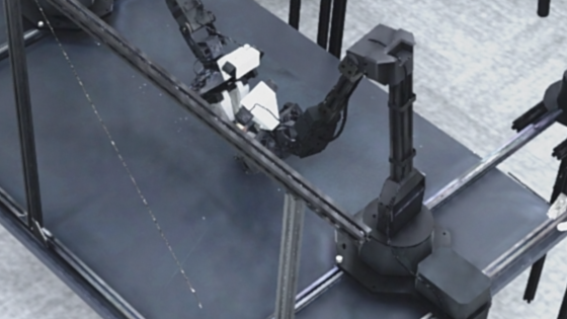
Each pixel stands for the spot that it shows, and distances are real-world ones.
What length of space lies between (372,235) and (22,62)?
65.7 centimetres

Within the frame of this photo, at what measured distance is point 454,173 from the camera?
8.794 feet

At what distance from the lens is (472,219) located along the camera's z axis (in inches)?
102.36

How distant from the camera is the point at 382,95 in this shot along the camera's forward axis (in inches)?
111.15

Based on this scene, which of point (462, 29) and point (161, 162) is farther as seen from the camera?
point (462, 29)

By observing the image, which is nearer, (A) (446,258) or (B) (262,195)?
(A) (446,258)

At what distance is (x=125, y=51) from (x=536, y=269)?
5.460 ft

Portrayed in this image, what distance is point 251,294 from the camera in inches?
96.29

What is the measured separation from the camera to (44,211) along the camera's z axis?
8.380ft

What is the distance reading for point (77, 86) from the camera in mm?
2792

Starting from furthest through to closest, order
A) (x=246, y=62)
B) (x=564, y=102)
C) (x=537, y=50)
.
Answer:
(x=537, y=50), (x=564, y=102), (x=246, y=62)

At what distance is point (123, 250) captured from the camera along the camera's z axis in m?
2.499

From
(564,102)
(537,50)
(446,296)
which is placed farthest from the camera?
(537,50)

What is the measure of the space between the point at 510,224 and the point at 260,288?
0.488 m

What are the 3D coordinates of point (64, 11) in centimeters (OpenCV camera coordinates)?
(-31.4, -21.2, 202.4)

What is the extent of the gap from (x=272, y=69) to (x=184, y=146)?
28.5cm

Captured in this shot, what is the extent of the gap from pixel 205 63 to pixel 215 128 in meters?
0.783

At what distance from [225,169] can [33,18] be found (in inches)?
21.76

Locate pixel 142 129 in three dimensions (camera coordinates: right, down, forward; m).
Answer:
(-0.271, -0.058, 2.718)

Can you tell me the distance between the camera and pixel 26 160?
2365 mm

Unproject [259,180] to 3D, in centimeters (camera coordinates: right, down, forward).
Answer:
(-4.4, 4.0, 263.8)

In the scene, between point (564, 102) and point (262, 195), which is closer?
point (262, 195)

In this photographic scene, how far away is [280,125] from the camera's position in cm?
253.3
